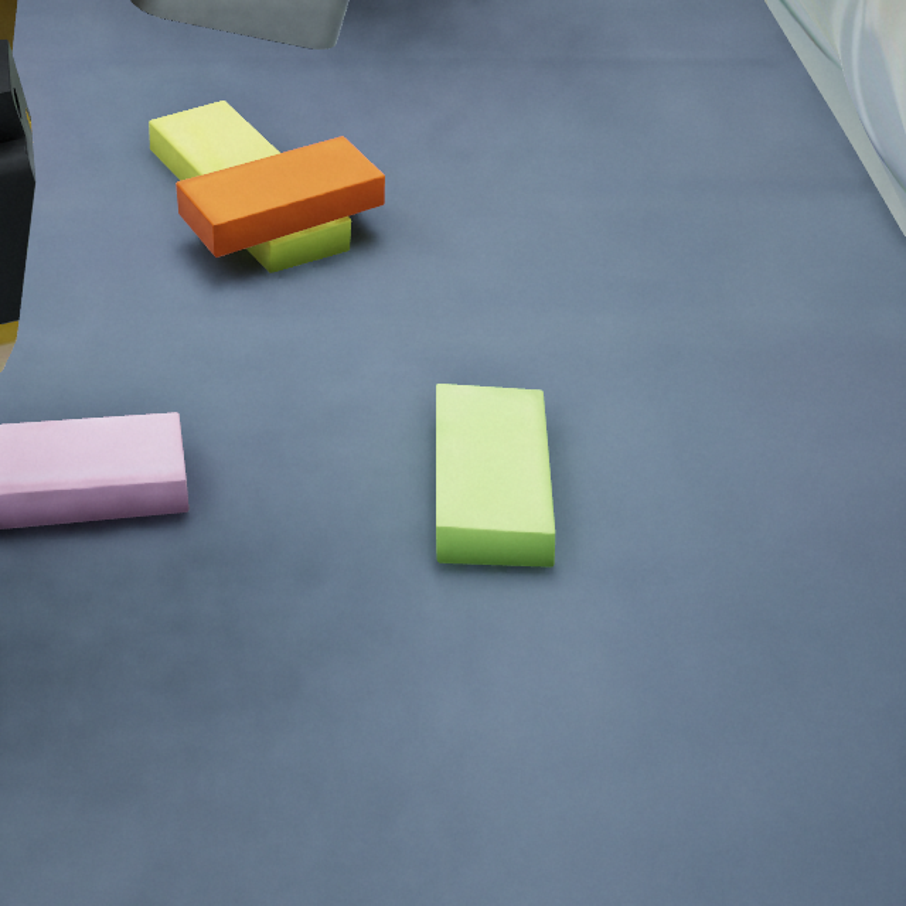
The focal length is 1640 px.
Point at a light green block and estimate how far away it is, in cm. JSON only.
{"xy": [476, 422], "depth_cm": 45.5}
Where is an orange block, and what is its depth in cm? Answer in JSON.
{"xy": [286, 208], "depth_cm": 52.0}
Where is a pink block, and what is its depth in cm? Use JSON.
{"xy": [146, 466], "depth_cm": 43.3}
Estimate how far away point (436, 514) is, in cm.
42.4
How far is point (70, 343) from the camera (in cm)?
49.6
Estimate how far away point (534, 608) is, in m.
0.42
